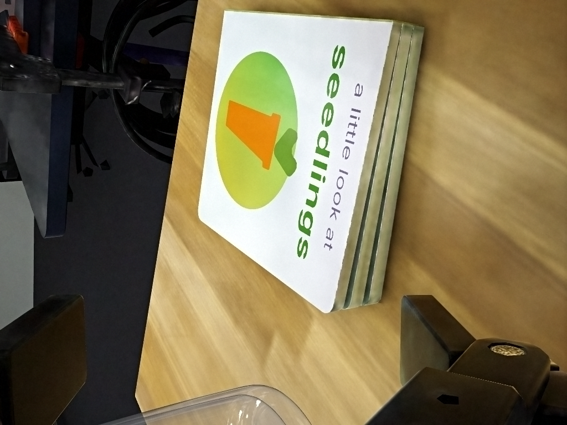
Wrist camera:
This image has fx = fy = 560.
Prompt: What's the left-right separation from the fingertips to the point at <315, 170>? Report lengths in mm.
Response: Best guess: 20 mm to the right.

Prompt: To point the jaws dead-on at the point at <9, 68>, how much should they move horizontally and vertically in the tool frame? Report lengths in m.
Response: Shift 0.181 m to the left and 0.094 m up.

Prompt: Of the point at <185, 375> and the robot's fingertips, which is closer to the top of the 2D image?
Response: The robot's fingertips are nearer the top of the 2D image than the point at <185, 375>.

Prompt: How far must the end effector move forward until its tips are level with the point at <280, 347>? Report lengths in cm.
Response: 10.3 cm or so.

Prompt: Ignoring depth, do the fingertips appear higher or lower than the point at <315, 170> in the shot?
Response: In the shot, the fingertips appear lower than the point at <315, 170>.

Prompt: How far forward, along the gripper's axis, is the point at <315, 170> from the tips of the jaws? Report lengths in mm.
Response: About 48 mm.

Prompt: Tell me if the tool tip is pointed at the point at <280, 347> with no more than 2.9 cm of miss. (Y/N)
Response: N.

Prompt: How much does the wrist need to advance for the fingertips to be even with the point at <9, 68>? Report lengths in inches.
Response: Around 10.4 in forward.

